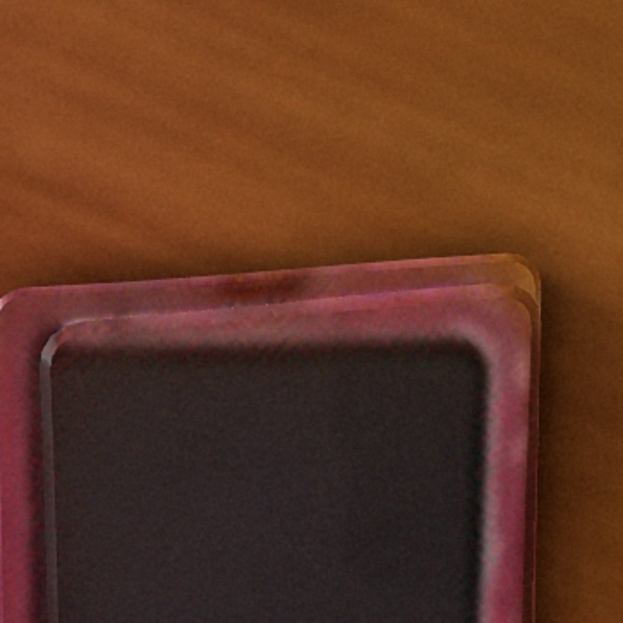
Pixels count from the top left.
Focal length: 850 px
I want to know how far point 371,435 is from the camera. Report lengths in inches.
5in.
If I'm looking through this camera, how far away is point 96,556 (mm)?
113mm.
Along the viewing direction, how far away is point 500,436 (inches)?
5in.
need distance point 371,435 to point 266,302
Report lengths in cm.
2cm.
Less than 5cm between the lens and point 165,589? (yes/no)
No.
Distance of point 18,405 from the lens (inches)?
5in.
